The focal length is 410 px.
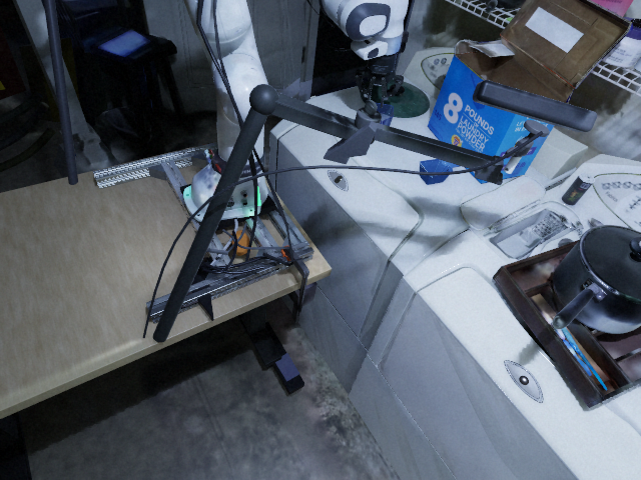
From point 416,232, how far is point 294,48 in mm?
1924

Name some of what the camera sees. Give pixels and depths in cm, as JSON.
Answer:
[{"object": "black spice can", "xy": [583, 178], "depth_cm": 109.2}, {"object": "grey saucepan", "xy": [622, 318], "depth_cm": 76.7}]

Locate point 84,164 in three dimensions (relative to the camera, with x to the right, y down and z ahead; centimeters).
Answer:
(-125.7, -40.3, 220.4)

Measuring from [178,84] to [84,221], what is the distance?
1.821m

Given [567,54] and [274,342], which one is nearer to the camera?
[567,54]

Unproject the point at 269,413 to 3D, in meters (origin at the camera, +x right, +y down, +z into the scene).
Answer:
(-0.196, 0.675, 1.607)

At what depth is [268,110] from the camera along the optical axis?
641 mm

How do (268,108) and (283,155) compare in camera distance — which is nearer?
(268,108)

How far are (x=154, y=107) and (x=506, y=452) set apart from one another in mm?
2680

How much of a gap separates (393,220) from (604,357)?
543 millimetres

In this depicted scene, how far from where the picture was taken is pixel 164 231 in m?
1.088

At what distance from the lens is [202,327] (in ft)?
3.104

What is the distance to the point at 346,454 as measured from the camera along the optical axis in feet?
5.062

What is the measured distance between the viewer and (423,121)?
1352 mm

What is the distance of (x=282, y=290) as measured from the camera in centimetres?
102.5

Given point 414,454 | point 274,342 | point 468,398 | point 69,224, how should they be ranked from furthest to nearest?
1. point 274,342
2. point 414,454
3. point 69,224
4. point 468,398

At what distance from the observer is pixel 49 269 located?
0.971 m

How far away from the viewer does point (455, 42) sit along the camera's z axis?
5.612ft
